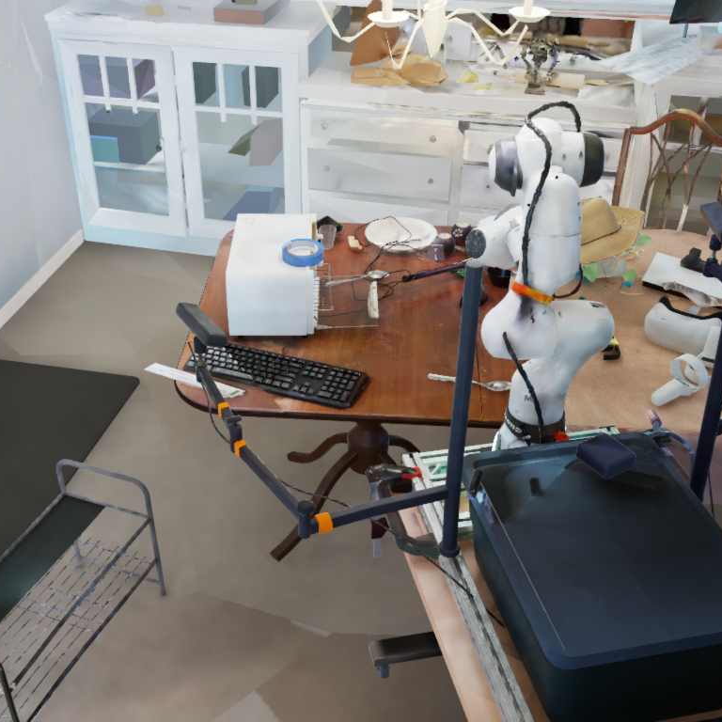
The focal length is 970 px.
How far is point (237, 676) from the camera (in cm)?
261.8
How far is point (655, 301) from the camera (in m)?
2.684
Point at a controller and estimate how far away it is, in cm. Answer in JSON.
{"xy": [670, 394], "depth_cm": 227.4}
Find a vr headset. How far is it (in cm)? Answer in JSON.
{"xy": [694, 337], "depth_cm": 240.8}
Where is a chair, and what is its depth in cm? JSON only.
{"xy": [629, 131], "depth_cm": 346.0}
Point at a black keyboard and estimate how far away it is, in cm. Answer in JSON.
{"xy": [273, 370], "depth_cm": 240.8}
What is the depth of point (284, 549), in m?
2.946
